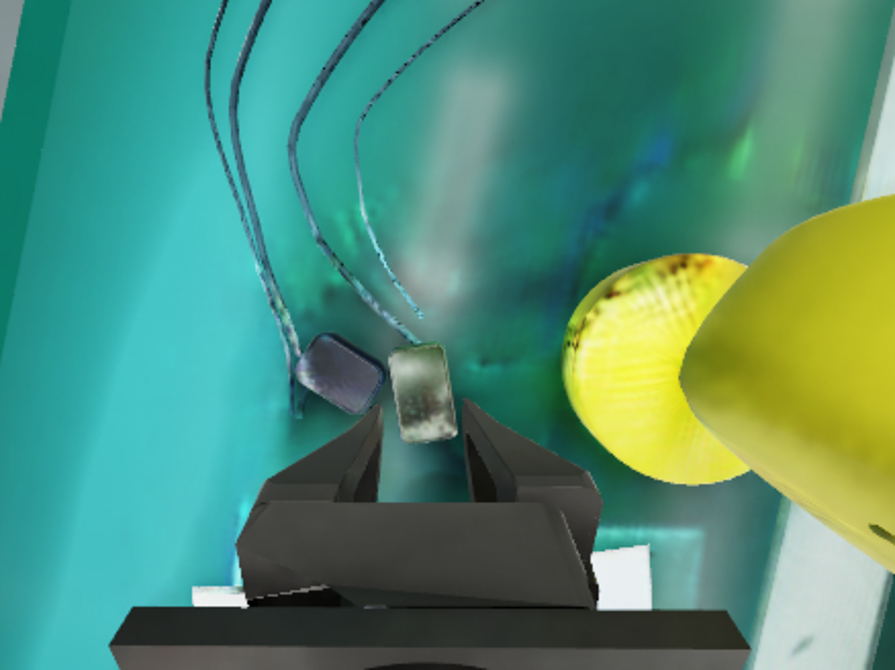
**Question:** How far the fingers are from the small black block at [358, 380], in millimetres?
**Answer:** 31 mm away.

**Question:** How far the fingers are from point [213, 131], in millimetres?
**Answer:** 160 mm away.

**Question:** How far the fingers are from point [39, 158], in millimetres?
**Answer:** 215 mm away.

